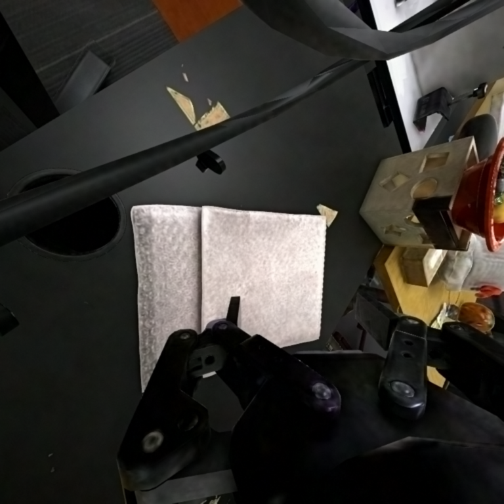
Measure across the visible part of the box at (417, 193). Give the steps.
Actual size ≈ 19.2 cm
Endpoints: (414, 247), (421, 149)
Apparent size = √((421 − 414)² + (247 − 149)²) = 98 px
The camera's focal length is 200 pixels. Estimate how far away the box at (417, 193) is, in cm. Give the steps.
Distance from the camera = focal length × actual size / apparent size = 200 × 19.2 / 98 = 39.2 cm
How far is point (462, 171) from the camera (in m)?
0.318
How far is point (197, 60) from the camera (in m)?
0.230
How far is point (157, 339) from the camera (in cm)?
23.2
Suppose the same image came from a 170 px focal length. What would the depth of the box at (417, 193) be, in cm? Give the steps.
Distance from the camera = focal length × actual size / apparent size = 170 × 19.2 / 98 = 33.3 cm
